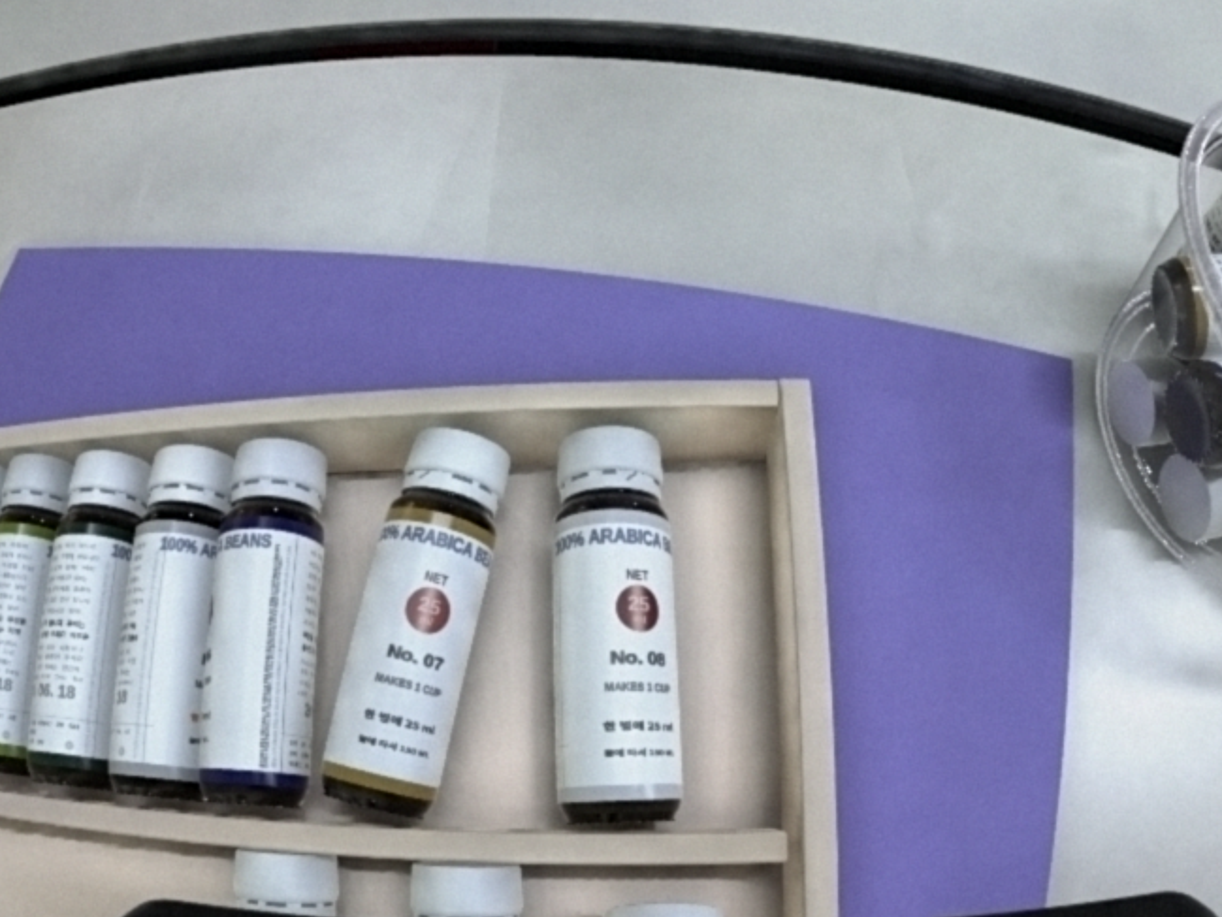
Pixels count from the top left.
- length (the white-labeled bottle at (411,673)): 2.5 inches
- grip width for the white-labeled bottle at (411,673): 0.9 inches
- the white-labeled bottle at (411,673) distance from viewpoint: 6.4 inches
